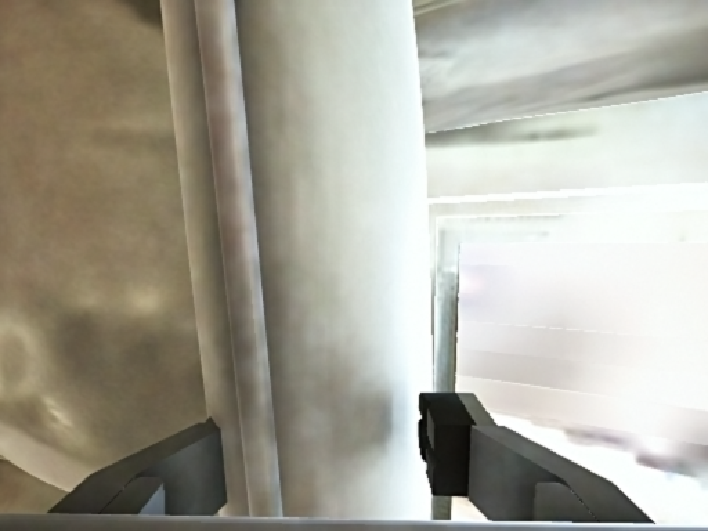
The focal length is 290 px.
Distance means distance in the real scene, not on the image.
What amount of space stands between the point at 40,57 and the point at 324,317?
257 millimetres

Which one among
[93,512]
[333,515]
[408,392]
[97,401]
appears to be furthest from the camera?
[97,401]

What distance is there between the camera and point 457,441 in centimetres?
6.7

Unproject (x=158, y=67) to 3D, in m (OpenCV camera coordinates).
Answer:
(-0.128, -0.130, 0.192)

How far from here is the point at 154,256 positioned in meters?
0.20

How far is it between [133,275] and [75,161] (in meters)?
0.08

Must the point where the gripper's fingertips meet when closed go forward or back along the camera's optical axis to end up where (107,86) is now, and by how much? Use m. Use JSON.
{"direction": "forward", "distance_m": 0.095}

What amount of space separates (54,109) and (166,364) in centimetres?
17.5

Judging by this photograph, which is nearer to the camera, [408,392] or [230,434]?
[230,434]

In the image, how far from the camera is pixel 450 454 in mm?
67

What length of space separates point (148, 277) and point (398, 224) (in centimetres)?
19.0

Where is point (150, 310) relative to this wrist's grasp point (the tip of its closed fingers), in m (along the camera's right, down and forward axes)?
(-0.140, -0.012, 0.115)

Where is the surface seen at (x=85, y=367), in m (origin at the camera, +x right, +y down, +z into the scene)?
(-0.189, 0.072, 0.206)

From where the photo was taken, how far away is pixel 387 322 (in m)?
0.08

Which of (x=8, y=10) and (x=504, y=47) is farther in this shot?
(x=504, y=47)

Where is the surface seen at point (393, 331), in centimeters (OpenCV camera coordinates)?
(1.1, 1.8, 8.2)

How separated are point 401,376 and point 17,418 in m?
0.34

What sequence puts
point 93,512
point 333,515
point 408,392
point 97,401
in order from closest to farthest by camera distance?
point 93,512 < point 333,515 < point 408,392 < point 97,401

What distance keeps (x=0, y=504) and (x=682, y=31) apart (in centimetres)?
91.4

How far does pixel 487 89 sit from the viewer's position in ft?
1.27

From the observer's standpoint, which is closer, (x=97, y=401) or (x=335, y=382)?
(x=335, y=382)

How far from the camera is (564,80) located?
1.132ft

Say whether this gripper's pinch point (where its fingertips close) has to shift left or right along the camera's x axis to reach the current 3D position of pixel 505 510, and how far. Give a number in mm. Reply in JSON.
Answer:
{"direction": "right", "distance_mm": 31}

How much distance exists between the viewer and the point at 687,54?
0.978 ft

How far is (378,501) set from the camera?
0.08m

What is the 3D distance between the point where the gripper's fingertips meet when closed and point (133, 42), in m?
0.26

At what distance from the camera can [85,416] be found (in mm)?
219
